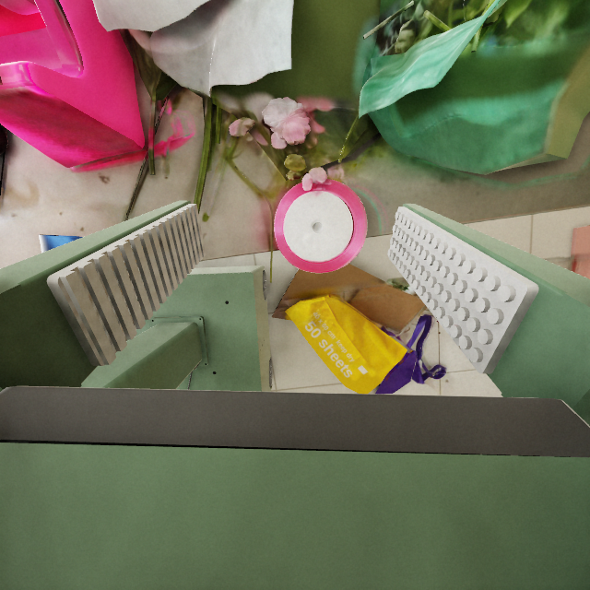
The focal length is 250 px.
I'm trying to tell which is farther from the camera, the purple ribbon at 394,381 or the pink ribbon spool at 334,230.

purple ribbon

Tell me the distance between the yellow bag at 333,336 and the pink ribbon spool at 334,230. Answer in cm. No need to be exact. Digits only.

87

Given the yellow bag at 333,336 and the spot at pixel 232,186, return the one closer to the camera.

spot at pixel 232,186

